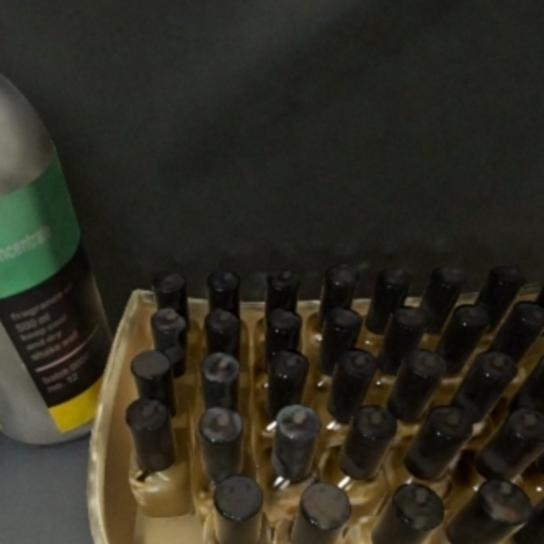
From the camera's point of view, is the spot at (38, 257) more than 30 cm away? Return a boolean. False
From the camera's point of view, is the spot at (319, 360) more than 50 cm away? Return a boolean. False
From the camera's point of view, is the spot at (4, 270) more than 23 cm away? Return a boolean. False
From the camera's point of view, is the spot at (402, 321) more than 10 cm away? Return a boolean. True
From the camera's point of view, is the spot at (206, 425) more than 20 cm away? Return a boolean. False
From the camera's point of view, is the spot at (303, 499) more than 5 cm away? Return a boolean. True
